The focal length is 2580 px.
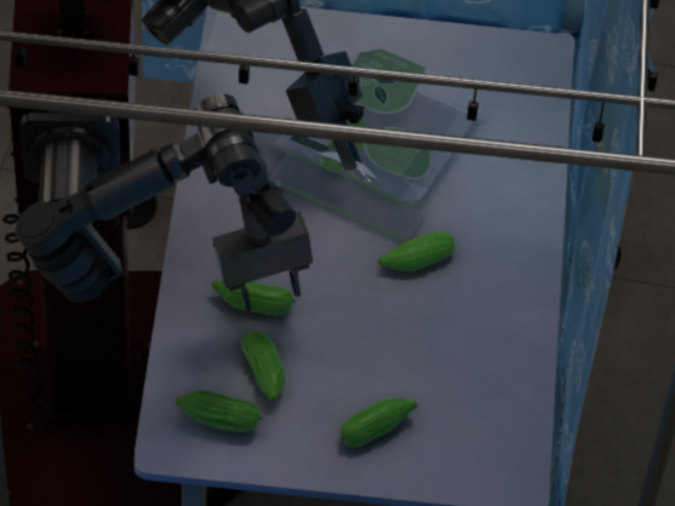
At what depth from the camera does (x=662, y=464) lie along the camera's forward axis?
3.618 m

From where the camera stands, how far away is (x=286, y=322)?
418.7cm

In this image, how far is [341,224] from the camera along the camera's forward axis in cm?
431.6

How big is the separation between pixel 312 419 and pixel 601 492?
1.001 m

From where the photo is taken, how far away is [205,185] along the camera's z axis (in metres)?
4.354

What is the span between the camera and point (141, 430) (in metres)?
4.047

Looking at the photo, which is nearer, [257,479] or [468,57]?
[257,479]

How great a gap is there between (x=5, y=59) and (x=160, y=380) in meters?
1.572

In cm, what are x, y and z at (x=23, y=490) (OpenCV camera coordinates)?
(-54.1, 41.0, 445.1)

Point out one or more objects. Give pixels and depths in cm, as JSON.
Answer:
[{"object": "green vegetable", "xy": [425, 256], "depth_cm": 423.2}]

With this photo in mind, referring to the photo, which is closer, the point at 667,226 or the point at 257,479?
the point at 257,479

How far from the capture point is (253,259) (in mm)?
3992

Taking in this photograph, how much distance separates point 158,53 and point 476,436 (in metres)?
1.116

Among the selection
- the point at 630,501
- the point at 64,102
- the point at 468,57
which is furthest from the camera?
the point at 630,501

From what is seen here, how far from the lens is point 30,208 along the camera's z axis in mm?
3669

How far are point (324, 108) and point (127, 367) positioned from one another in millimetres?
616

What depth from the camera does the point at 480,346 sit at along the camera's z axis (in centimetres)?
417.5

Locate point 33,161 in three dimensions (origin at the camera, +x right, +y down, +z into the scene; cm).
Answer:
(-45.0, -13.5, 382.4)
